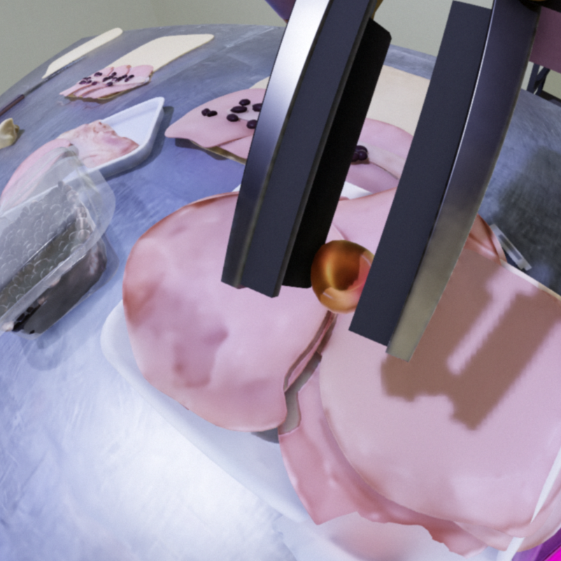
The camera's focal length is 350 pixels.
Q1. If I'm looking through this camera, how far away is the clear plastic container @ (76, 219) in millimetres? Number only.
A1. 183

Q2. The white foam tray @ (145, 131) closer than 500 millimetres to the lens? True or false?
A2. True

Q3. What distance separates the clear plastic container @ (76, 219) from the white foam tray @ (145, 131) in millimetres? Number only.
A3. 201

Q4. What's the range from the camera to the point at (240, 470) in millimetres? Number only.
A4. 127

